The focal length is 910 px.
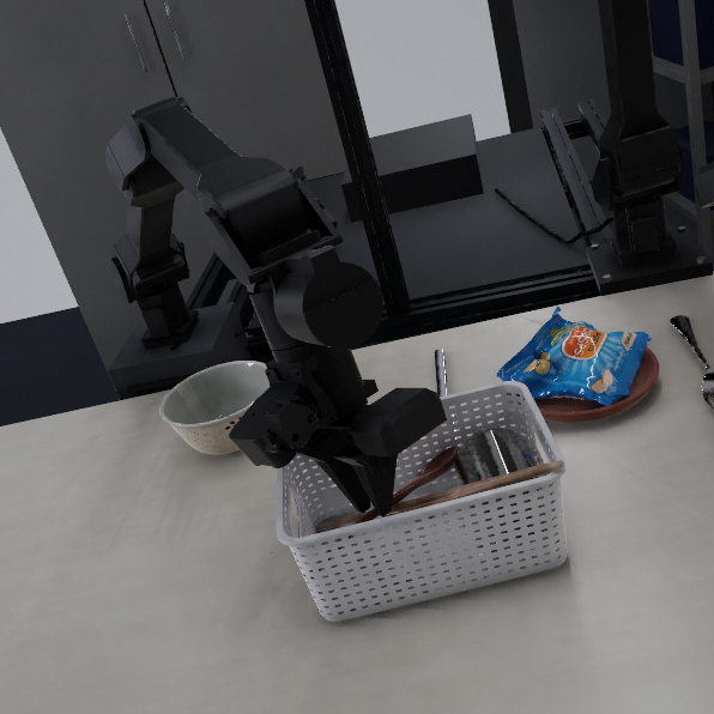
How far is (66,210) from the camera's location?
94.88 inches

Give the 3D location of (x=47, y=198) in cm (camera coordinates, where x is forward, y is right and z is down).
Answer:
(239.0, -81.2, -41.6)

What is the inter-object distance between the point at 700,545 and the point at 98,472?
24.58 inches

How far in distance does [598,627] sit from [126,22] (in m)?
1.996

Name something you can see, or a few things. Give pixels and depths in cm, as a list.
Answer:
- silver fork (712, 381): 84.7 cm
- brown plate (573, 413): 83.1 cm
- white basket (379, 550): 66.9 cm
- red wooden spoon (445, 463): 75.8 cm
- blue chip bag (576, 363): 86.7 cm

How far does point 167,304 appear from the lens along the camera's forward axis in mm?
1146

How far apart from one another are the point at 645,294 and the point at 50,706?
740 mm

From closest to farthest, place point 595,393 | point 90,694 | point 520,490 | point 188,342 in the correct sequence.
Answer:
point 520,490 < point 90,694 < point 595,393 < point 188,342

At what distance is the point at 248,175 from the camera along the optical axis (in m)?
0.668

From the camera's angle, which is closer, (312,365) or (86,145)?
(312,365)

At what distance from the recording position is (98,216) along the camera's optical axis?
242.8 centimetres

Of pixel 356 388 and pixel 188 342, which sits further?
pixel 188 342

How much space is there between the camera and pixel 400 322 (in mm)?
1223

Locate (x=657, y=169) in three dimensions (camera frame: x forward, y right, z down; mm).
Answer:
(988, 322, -201)

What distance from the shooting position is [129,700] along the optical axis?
0.685 metres

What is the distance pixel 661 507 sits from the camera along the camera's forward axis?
725 mm

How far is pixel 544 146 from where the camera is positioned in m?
1.672

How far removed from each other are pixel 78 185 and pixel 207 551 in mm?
1785
